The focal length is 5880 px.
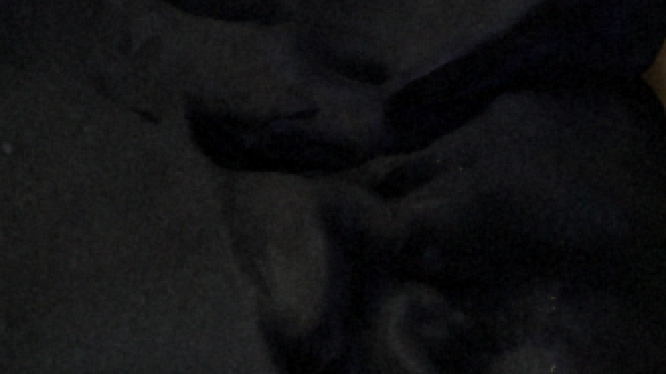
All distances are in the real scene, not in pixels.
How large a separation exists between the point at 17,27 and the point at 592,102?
0.100 m

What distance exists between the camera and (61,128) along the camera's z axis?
3.178ft

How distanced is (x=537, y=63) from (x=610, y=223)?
0.036 m

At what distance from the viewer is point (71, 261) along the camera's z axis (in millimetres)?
963

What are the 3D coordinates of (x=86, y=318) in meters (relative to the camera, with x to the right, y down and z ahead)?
(-0.040, 0.021, 0.957)

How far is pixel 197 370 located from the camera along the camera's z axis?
0.947 meters

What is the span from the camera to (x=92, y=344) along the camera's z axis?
3.129ft

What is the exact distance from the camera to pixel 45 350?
3.146 ft

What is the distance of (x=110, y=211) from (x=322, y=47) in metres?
0.050

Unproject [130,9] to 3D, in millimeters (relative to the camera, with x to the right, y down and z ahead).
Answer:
(-33, -29, 969)

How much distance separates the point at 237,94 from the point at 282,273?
3.3 cm

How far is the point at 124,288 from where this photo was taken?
95.7 cm

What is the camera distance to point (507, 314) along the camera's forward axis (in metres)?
0.981

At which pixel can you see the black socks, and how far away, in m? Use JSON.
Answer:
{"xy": [288, 338], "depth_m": 0.952}

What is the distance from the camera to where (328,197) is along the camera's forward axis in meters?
0.965
